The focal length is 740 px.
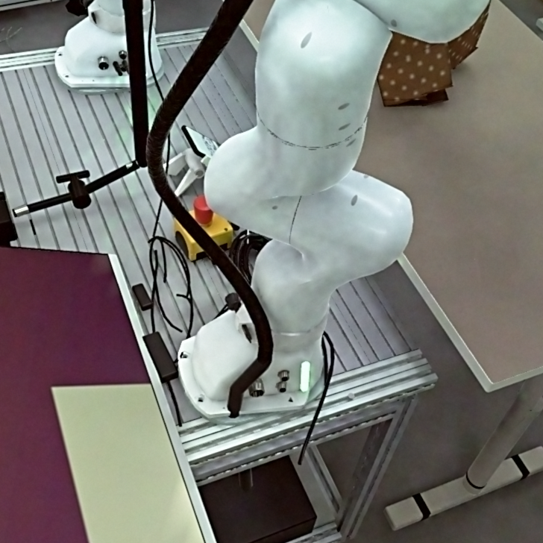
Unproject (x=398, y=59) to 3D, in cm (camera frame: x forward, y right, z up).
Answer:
(132.8, 22.7, 37.9)

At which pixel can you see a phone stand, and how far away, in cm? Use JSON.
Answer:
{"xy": [177, 166], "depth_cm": 140.3}

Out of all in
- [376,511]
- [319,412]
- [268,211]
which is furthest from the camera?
[376,511]

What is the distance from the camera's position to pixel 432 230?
3.920 ft

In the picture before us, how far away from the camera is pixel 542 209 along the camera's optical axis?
1.25m

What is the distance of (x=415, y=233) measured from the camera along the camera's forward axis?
1.19 m

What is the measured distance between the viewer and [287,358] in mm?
1037

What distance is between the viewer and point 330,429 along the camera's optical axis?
3.778 ft

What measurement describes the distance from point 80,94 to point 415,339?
116.8 centimetres

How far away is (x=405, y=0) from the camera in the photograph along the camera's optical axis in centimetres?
59.3

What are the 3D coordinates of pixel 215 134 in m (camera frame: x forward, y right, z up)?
(1.509, -0.114, 0.278)

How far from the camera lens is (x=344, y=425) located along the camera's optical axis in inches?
45.66

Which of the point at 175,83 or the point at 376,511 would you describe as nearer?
the point at 175,83

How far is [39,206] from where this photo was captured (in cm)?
126.8

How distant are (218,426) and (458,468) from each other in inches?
40.92

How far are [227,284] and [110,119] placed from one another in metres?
0.49

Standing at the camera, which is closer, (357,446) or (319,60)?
(319,60)

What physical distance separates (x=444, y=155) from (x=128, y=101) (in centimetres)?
66.6
